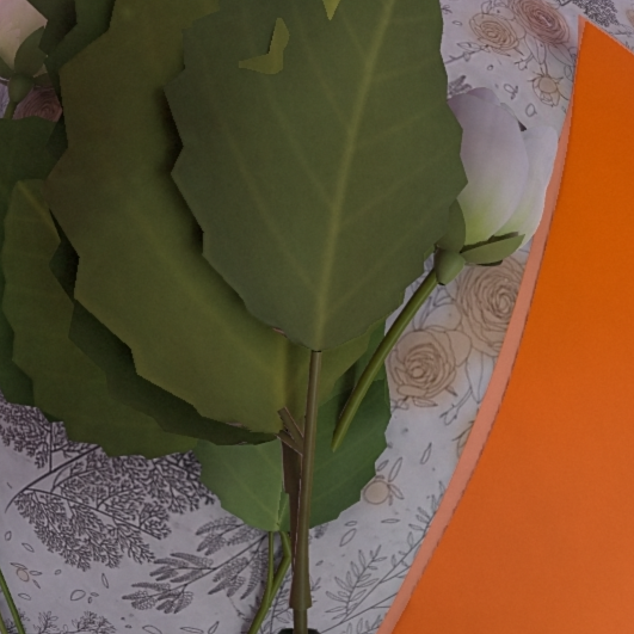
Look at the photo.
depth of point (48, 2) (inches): 1.5
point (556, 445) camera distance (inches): 5.9
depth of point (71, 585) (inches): 5.4
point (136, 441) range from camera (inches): 4.3
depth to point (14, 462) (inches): 5.5
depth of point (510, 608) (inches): 5.7
